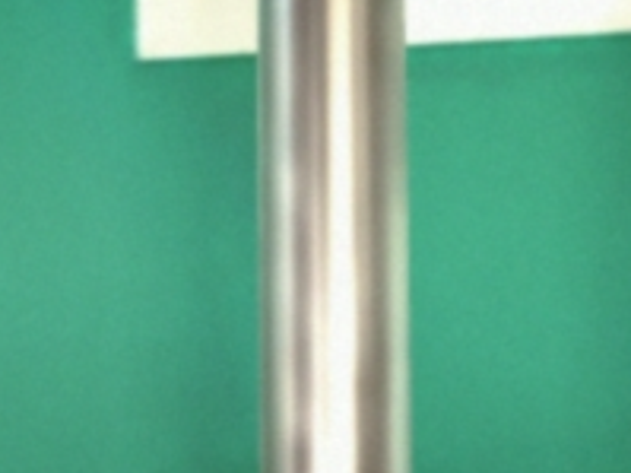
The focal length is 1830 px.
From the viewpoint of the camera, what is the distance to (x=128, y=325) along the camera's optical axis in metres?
0.27

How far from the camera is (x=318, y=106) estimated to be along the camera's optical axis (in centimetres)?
18.8

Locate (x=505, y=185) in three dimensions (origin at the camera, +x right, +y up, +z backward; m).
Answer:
(0.028, 0.007, -0.267)

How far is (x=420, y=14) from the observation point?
27.3cm

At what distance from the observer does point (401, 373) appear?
0.614ft

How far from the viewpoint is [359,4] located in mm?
190

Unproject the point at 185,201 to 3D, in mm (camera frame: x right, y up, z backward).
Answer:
(-20, 5, -276)

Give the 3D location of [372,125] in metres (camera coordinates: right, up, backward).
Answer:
(0.006, 0.011, -0.188)

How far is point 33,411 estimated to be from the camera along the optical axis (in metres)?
0.28

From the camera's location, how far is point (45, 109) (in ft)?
0.93

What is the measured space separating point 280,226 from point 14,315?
3.96 inches

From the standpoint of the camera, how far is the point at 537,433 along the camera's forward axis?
0.855ft

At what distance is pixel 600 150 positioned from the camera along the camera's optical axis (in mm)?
265
